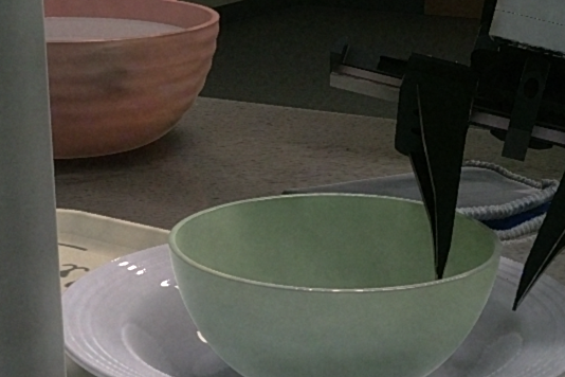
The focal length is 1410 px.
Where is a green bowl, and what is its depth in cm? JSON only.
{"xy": [316, 272], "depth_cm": 64.8}
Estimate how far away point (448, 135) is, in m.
0.574
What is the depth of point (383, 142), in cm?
104.8
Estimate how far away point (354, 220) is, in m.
0.647
